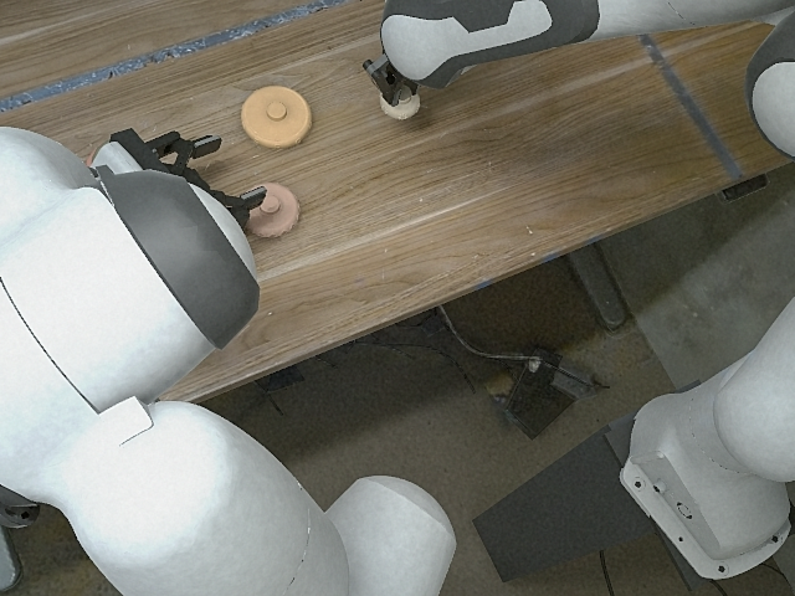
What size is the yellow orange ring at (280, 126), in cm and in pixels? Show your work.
Physical size ~ 9.3 cm
Edges: (240, 117), (311, 117)
Size in the image = 311 - 240 = 71 px
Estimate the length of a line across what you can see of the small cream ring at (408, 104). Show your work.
Physical size ~ 5.0 cm
Edges: (382, 110), (418, 96)
Size in the image = sqrt((418 - 382)**2 + (110 - 96)**2) = 39 px
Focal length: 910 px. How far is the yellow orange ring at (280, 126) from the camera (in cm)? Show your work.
Depth = focal length * physical size / size in the image = 910 * 9.3 / 71 = 119.2 cm
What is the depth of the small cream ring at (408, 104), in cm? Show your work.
Depth = focal length * physical size / size in the image = 910 * 5.0 / 39 = 116.7 cm
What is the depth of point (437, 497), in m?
1.930
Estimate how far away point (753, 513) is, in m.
1.007
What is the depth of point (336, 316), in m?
1.128
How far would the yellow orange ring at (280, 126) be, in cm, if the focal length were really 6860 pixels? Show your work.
Depth = focal length * physical size / size in the image = 6860 * 9.3 / 71 = 898.6 cm
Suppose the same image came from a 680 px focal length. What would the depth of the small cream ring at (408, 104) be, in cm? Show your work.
Depth = focal length * physical size / size in the image = 680 * 5.0 / 39 = 87.2 cm
